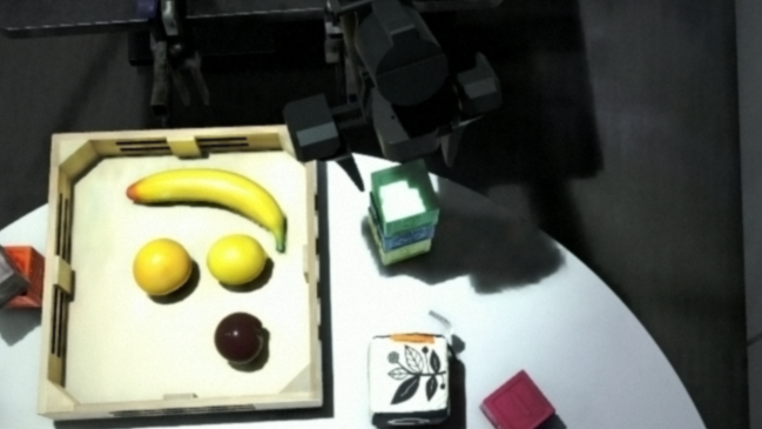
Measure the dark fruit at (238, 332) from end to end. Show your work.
True size ≈ 5.2 cm
Edges: (238, 311), (238, 363)
Size in pixels = 363 - 311 = 52 px
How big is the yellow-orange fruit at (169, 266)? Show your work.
True size ≈ 5.9 cm
Edges: (132, 266), (191, 266)
Size in pixels = 191 - 132 = 59 px
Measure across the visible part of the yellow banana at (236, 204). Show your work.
True size ≈ 15.2 cm
Edges: (151, 175), (284, 221)
Size in pixels = √((284 - 151)² + (221 - 175)²) = 141 px
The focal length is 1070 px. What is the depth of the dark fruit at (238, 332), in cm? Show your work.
Depth = focal length · true size / size in pixels = 1070 · 5.2 / 52 = 107.0 cm
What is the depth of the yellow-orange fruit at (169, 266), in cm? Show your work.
Depth = focal length · true size / size in pixels = 1070 · 5.9 / 59 = 107.0 cm
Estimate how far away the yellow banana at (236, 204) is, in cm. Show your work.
Depth = focal length · true size / size in pixels = 1070 · 15.2 / 141 = 115.3 cm
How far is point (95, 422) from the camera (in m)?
1.099
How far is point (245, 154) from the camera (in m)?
1.190
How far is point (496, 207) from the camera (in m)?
1.184
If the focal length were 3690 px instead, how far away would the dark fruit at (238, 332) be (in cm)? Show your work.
Depth = focal length · true size / size in pixels = 3690 · 5.2 / 52 = 369.0 cm
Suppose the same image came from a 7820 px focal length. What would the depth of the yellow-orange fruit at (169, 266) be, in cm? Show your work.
Depth = focal length · true size / size in pixels = 7820 · 5.9 / 59 = 782.0 cm
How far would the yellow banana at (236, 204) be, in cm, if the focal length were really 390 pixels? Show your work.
Depth = focal length · true size / size in pixels = 390 · 15.2 / 141 = 42.0 cm
